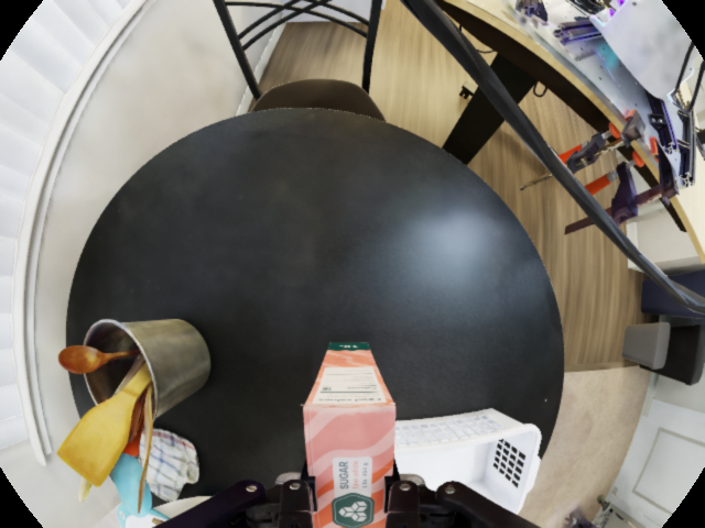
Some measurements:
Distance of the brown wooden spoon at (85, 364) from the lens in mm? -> Its depth is about 221 mm.
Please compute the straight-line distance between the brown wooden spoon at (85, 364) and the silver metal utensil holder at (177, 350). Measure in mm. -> Close to 137 mm.
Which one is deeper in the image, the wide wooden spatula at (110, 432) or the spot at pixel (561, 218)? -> The spot at pixel (561, 218) is farther.
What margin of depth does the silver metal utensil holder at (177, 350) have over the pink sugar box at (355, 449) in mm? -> Approximately 204 mm.
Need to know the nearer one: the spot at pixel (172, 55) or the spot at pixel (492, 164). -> The spot at pixel (172, 55) is nearer the lens.
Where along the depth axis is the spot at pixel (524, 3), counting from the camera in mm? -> It's 203 mm away.
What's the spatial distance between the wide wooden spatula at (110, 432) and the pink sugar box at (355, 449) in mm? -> Best guess: 269 mm.
